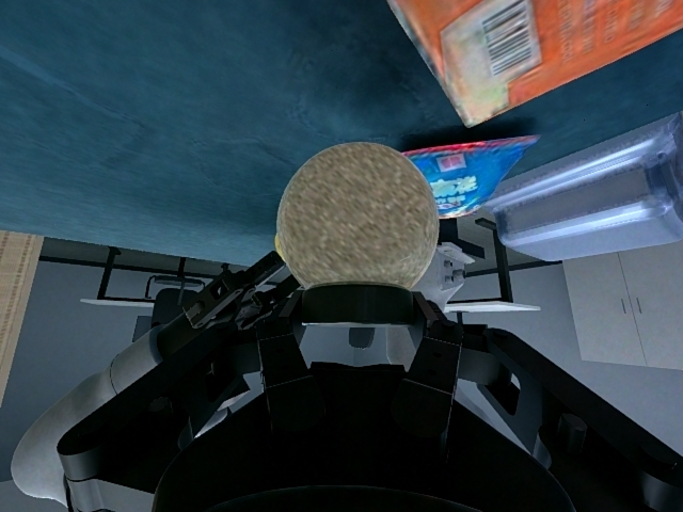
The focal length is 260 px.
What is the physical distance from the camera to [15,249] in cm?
75.3

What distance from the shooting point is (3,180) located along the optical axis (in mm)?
343

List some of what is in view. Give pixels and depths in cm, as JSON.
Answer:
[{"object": "speckled jar", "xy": [382, 198], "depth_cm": 12.6}]

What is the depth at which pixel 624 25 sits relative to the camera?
0.340ft

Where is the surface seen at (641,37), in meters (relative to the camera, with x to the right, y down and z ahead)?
(0.125, -0.091, 0.108)

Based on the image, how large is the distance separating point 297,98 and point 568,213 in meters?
0.417

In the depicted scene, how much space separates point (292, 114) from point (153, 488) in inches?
9.33

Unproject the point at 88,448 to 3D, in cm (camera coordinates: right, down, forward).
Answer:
(-5.6, 4.2, 5.7)

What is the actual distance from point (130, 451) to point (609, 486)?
0.110m

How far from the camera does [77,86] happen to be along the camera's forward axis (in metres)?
0.200

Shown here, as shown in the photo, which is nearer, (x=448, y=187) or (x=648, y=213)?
(x=448, y=187)

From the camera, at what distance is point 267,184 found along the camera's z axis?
332 millimetres

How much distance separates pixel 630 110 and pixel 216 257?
78.1 centimetres

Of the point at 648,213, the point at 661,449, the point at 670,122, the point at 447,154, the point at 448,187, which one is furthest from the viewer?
the point at 648,213

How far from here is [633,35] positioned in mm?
107

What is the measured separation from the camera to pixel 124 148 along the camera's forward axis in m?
0.271

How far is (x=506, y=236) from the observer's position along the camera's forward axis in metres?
0.458

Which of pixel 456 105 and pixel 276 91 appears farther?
pixel 276 91
